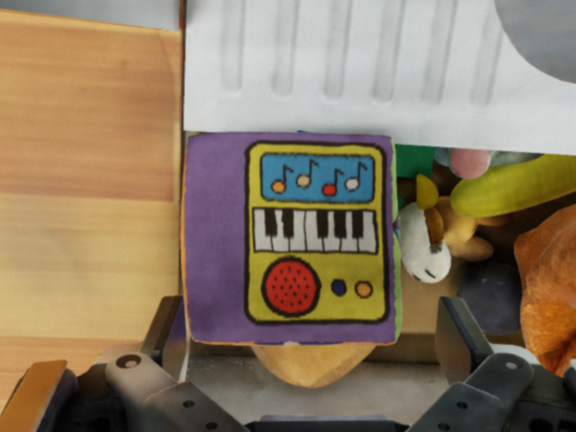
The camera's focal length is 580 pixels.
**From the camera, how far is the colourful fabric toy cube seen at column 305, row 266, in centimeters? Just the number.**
20.5

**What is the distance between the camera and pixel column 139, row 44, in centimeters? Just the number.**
20.1

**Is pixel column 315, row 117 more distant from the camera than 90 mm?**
Yes.

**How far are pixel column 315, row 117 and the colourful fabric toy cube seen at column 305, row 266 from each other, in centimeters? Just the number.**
5.5

